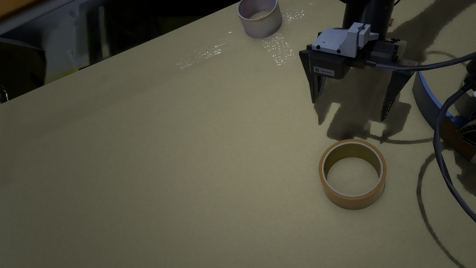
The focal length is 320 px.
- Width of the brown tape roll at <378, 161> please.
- 8.9 cm or so.
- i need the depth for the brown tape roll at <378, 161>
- Somewhere near 44.9 cm.
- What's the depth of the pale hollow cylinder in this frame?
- I'd say 67.5 cm.
